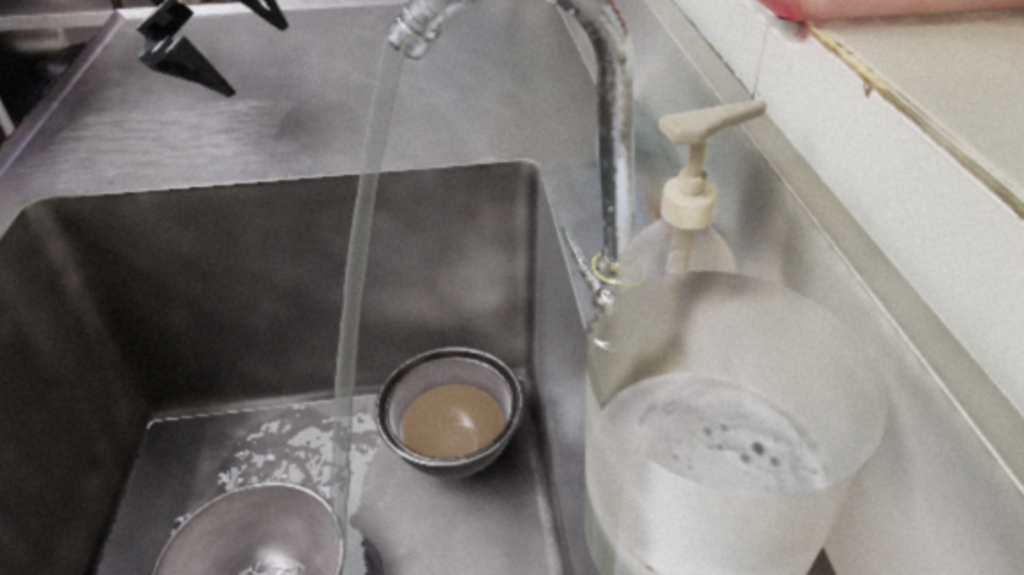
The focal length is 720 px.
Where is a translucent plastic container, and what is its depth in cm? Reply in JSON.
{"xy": [712, 422], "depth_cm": 42.2}
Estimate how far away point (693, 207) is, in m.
0.403
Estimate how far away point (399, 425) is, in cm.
83.7
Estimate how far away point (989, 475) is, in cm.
28.4
